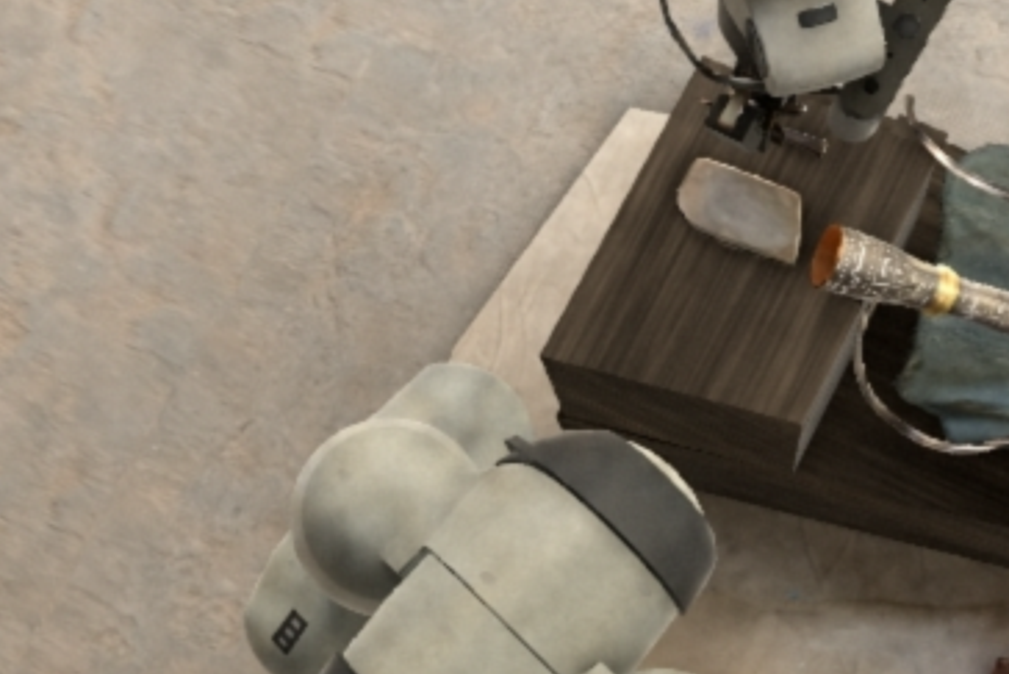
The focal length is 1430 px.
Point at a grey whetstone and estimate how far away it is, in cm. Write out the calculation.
Position in the image: (727, 198)
Opposite edges: (679, 188), (800, 233)
Size in the image = √((800 - 679)² + (233 - 188)²) = 129 px
Actual size ≈ 9.6 cm
Distance = focal length · actual size / size in the image = 1430 · 9.6 / 129 = 106.4 cm
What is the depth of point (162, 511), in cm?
140.7
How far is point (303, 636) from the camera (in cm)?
93.6
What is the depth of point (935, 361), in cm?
111.5
